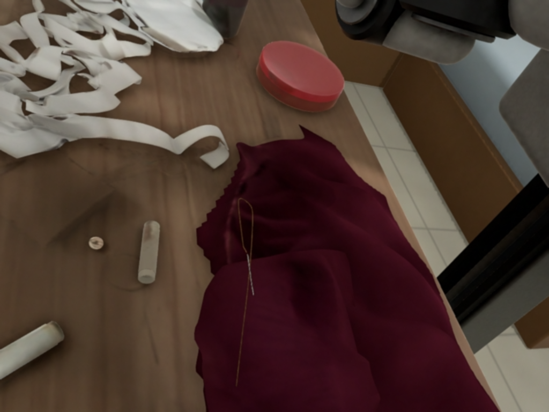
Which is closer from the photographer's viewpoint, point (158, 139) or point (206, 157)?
point (158, 139)

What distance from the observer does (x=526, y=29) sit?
0.254 metres

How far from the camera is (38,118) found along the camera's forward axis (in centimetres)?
44.4

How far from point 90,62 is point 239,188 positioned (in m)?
0.201

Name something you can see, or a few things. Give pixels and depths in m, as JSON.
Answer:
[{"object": "tangled white elastic band", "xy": [19, 131], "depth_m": 0.441}, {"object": "red round tin", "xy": [295, 101], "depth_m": 0.630}, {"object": "whitish cylinder", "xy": [151, 234], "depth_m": 0.423}, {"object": "dark round jar", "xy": [223, 14], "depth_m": 0.661}, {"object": "white thread spool", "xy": [44, 339], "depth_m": 0.338}]

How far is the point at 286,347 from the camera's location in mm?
346

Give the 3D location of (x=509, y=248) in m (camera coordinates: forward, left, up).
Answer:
(0.804, -0.352, -0.064)

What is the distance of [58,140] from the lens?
45.1cm

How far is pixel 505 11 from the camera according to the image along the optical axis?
25.8 cm

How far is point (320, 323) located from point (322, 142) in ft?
0.888

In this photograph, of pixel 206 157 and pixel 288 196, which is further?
pixel 206 157

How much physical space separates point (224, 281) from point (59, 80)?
0.270 meters

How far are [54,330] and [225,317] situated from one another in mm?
109

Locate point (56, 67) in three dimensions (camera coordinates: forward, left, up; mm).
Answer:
(514, 209, 133)

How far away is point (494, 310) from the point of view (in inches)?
33.56

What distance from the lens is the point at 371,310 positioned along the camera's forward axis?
0.432 metres

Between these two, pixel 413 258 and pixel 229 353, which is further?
pixel 413 258

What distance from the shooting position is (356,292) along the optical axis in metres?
0.442
